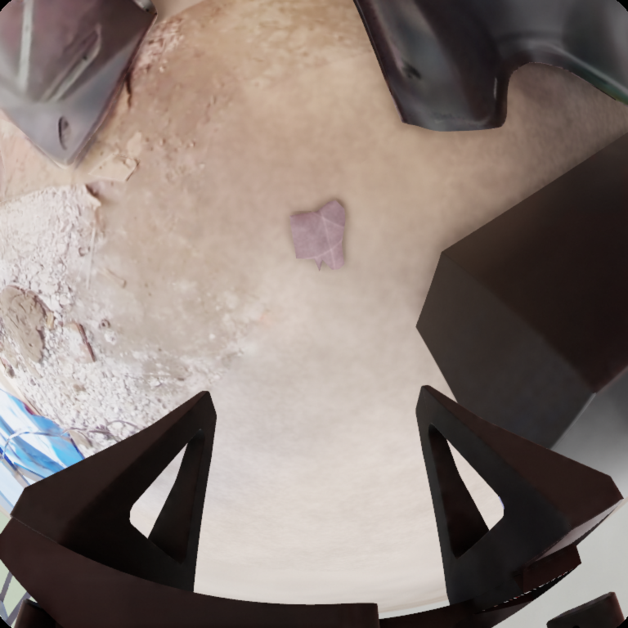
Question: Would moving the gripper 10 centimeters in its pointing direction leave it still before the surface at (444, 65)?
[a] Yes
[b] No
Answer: a

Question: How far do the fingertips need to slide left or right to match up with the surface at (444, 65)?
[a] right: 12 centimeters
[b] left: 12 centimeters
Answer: a

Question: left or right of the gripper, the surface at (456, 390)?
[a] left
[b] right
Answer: b

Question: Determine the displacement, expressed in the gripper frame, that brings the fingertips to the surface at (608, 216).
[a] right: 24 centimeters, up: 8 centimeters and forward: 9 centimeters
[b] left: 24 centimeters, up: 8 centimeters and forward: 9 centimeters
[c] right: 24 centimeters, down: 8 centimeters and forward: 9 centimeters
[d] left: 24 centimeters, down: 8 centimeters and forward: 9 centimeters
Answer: a

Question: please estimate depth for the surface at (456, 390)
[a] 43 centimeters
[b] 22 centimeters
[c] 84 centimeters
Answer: b

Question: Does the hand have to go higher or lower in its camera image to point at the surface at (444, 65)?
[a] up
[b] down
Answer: a

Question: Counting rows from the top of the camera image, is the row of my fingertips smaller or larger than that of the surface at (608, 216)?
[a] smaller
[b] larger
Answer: b

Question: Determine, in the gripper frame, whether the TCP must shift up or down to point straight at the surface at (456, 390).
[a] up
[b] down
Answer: b

